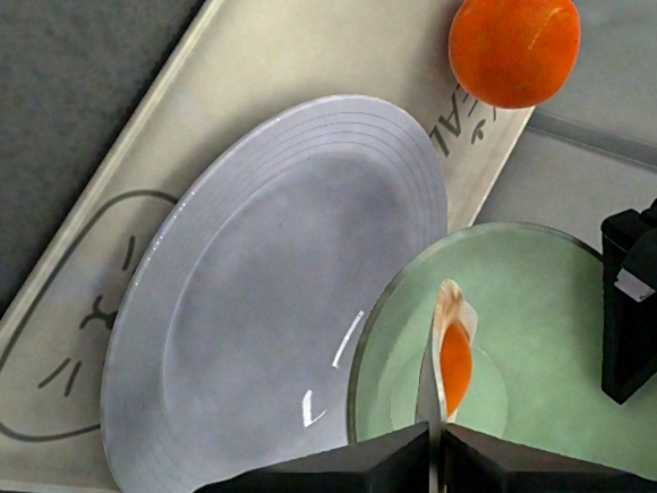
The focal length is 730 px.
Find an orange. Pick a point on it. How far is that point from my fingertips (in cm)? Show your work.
Where the fingertips would meet: pixel (435, 431), depth ≈ 18.6 cm
Orange: pixel (522, 33), depth ≈ 38.8 cm
Ahead = object depth − fingertip depth = 38.8 − 18.6 = 20.2 cm
Right of the fingertips ≈ 4.6 cm
Down from the fingertips ≈ -15.8 cm
Straight-line distance = √(ahead² + right² + down²) = √(20.2² + 4.6² + (-15.8)²) = 26.1 cm
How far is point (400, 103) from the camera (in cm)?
41.6
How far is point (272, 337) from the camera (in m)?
0.389
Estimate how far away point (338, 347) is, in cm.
43.0
